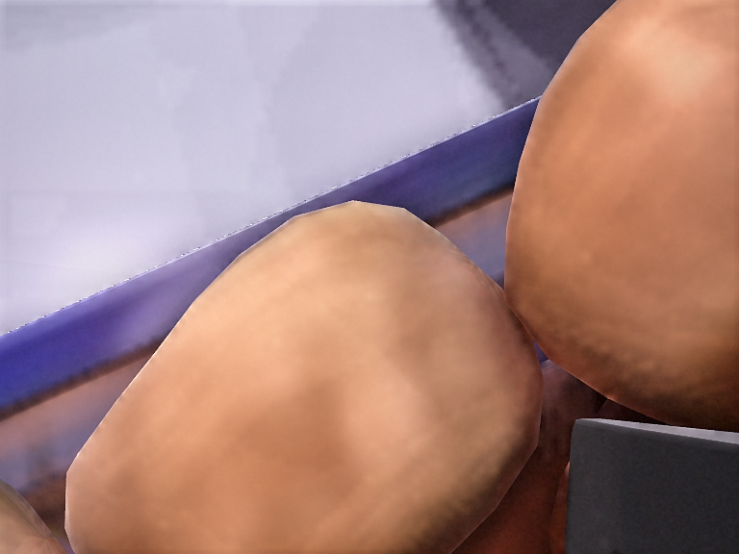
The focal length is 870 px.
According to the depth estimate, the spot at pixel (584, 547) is 76 mm from the camera.
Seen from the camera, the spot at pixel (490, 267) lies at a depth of 120 mm.
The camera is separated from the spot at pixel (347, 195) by 97 mm.
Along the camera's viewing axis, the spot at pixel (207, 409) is 81 mm out.
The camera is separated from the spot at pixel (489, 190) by 97 mm.
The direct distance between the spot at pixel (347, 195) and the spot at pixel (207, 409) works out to 30 mm.
